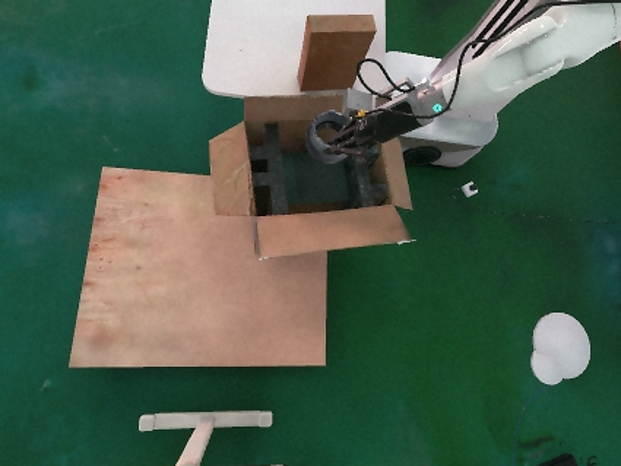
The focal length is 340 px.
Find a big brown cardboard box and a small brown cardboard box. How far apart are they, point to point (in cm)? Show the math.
Big brown cardboard box: at (271, 230), depth: about 88.6 cm
Small brown cardboard box: at (336, 54), depth: about 95.2 cm
Offset across the image: about 52.4 cm
Depth offset = 95.2 - 88.6 = 6.6 cm
Total distance = sqrt(offset across the image^2 + depth offset^2) = sqrt(52.4^2 + 6.6^2) = 52.8 cm
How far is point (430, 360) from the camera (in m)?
1.687
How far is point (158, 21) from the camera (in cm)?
181.8
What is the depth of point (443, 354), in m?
1.705
